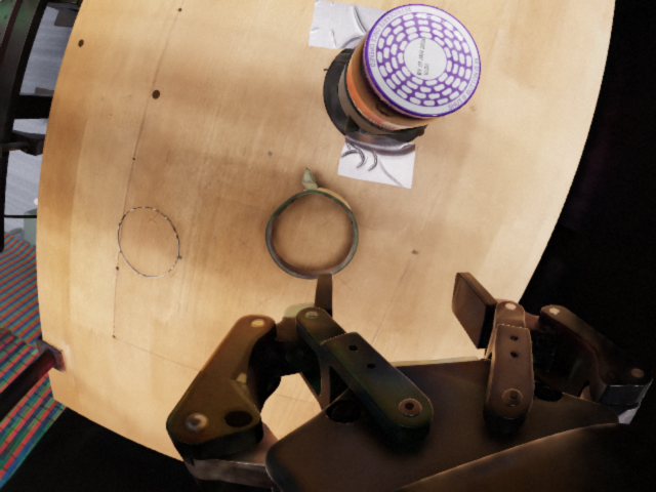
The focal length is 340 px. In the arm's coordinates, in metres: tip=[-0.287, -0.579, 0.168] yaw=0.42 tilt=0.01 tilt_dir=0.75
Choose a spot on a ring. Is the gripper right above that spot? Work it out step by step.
Ring: pixel (309, 185)
Spot straight below the gripper: (362, 218)
Gap right in the picture ≈ -0.049 m
Gap up in the picture ≈ 0.033 m
Picture right, in the arm's axes = (cos(yaw), sin(yaw)) = (cos(0.42), sin(0.42)) = (0.913, 0.408)
Picture up, in the arm's axes = (-sin(yaw), cos(yaw)) = (-0.408, 0.913)
Move = gap right × picture right + gap up × picture up = -0.049 × (0.913, 0.408) + 0.033 × (-0.408, 0.913) = (-0.058, 0.010) m
New position = tip + move = (-0.287, -0.579) + (-0.058, 0.010) = (-0.345, -0.569) m
Length of the move = √((-0.058)² + 0.010²) = 0.059 m
Lined up (within 0.02 m)? 0.059 ≥ 0.02, so no
